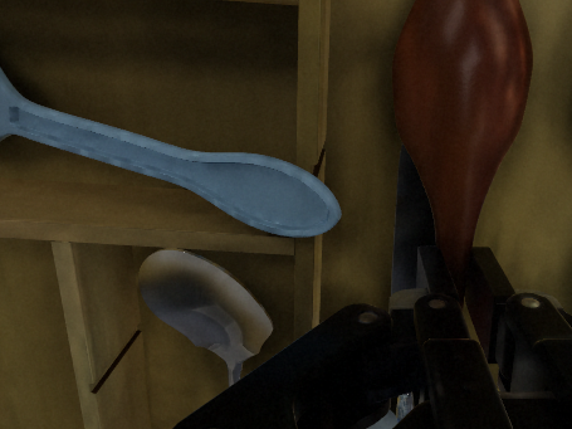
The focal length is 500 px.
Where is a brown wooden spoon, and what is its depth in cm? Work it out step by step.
Pixel: (460, 103)
Edge pixels: (394, 114), (512, 143)
Size in the image = sqrt((512 - 394)**2 + (143 - 114)**2) = 122 px
True size ~ 3.8 cm
Depth = focal length * true size / size in the image = 500 * 3.8 / 122 = 15.6 cm
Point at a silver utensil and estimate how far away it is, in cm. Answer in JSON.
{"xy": [220, 302], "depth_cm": 16.2}
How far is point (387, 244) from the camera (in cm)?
17.5
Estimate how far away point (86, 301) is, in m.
0.146
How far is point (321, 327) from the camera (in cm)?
11.6
